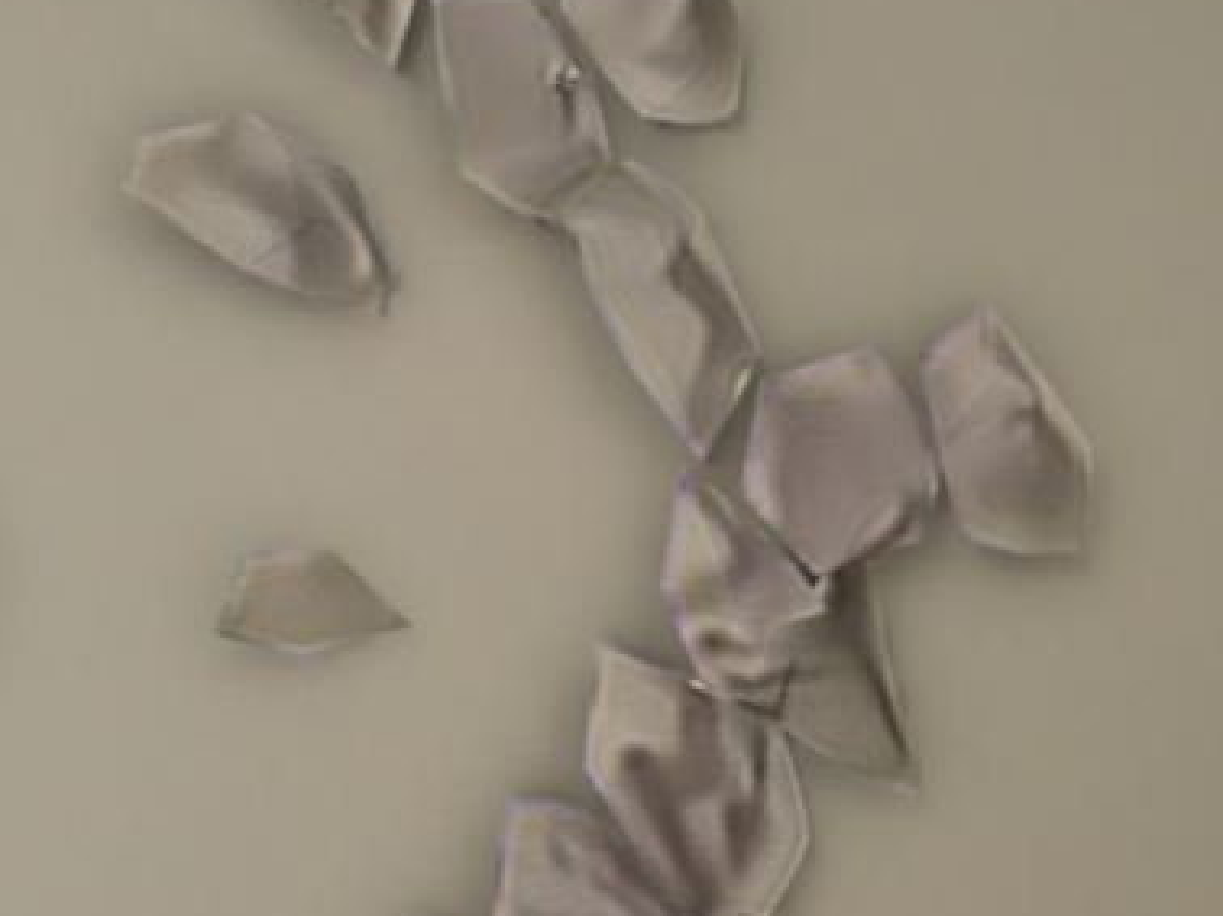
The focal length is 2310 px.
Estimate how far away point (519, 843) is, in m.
0.273
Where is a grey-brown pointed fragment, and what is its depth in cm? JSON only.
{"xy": [839, 707], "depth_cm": 27.8}
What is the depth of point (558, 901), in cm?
27.1
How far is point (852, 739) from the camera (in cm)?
27.8
